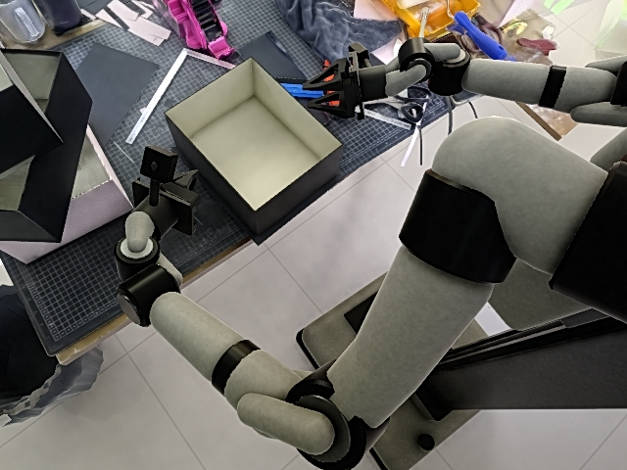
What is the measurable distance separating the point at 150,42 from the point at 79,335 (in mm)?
615

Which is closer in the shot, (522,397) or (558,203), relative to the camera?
(558,203)

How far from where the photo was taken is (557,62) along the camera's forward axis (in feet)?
6.577

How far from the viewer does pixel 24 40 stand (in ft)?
2.988

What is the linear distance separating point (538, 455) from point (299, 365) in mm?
786

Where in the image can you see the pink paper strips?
(148, 29)

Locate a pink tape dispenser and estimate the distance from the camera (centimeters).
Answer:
(179, 12), 89.4 centimeters

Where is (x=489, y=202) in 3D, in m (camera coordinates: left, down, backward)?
(-0.118, -0.022, -0.307)

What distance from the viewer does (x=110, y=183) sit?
698 mm

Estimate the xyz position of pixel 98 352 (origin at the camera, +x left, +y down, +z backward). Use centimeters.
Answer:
(66.9, 36.3, -136.8)

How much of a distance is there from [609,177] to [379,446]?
1.119 metres

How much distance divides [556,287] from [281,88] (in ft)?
2.007

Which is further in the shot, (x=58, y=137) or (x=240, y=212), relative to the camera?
(x=240, y=212)

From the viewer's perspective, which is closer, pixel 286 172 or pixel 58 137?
pixel 58 137

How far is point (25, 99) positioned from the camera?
1.625ft

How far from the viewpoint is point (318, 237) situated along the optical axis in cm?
162.3

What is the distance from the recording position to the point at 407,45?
2.430 ft

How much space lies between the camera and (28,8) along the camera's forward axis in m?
0.863

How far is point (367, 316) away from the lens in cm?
38.8
